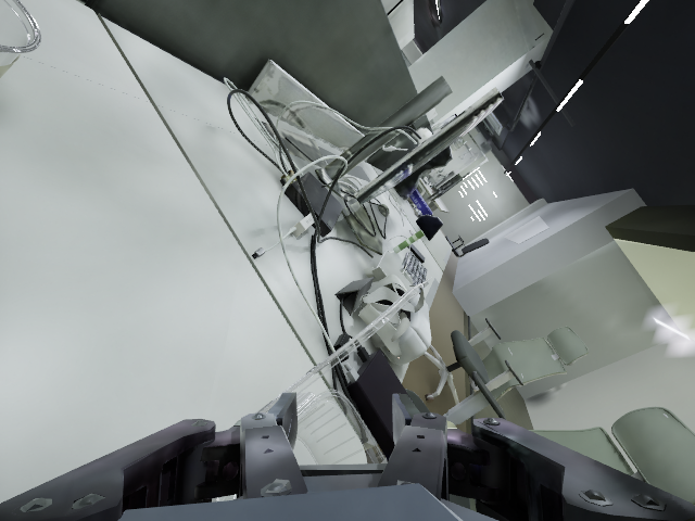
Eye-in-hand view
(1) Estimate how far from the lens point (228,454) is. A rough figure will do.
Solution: 11 centimeters
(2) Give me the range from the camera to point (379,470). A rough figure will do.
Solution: 9 centimeters
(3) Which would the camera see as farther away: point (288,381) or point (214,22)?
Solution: Point (214,22)
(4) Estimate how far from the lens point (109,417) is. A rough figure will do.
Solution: 24 centimeters
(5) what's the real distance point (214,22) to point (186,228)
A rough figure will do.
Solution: 52 centimeters
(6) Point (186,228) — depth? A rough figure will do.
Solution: 41 centimeters
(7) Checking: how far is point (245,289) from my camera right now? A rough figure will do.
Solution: 43 centimeters
